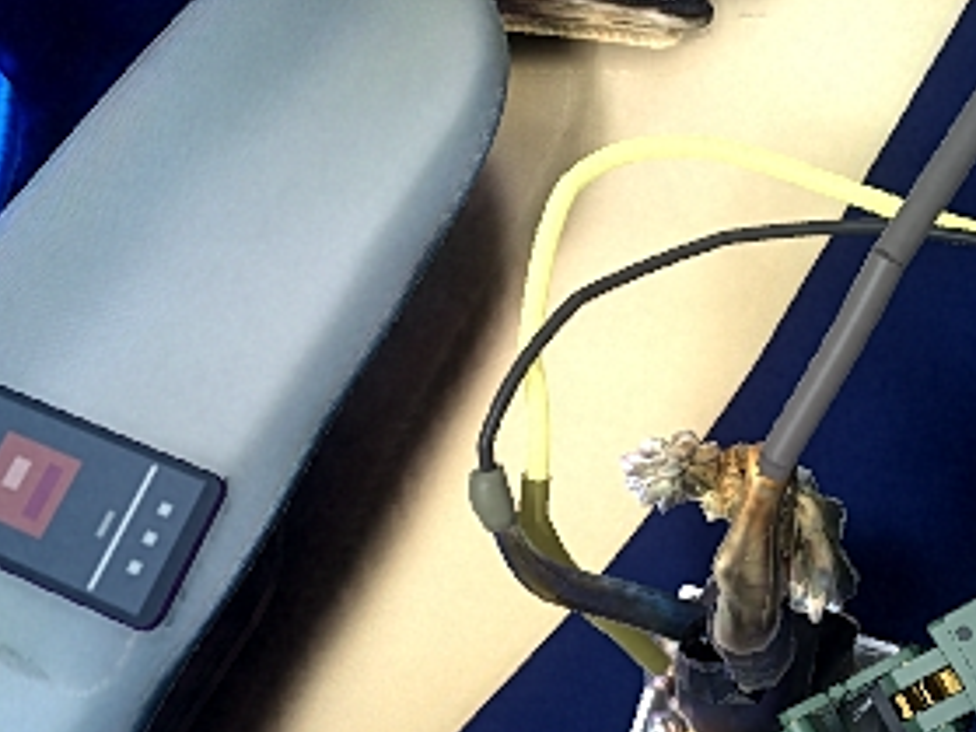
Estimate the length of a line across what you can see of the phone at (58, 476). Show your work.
Physical size ≈ 7.5 cm
Edge pixels: (14, 577), (84, 420)
Size in pixels = √((84 - 14)² + (577 - 420)²) = 172 px
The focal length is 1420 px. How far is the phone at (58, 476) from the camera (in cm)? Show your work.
Depth = focal length · physical size / size in pixels = 1420 · 7.5 / 172 = 61.9 cm
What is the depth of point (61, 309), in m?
0.694
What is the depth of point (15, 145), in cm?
87.9
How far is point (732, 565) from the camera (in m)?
0.425
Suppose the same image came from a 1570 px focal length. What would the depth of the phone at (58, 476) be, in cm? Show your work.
Depth = focal length · physical size / size in pixels = 1570 · 7.5 / 172 = 68.5 cm
